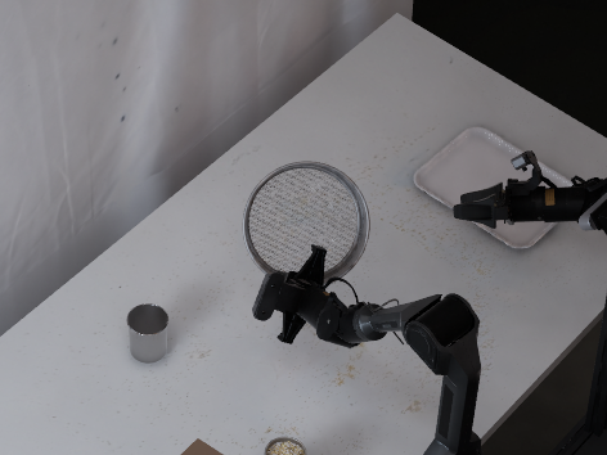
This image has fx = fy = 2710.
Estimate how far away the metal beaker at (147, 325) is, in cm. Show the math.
Physical size: about 10.1 cm
Edge pixels: (147, 303), (147, 363)
Size in the image = 363 - 303 = 60 px
Distance = focal length * physical size / size in the image = 2710 * 10.1 / 60 = 456.2 cm
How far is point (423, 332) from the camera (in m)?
3.993
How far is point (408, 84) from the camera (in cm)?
497.1
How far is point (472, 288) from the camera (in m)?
4.645
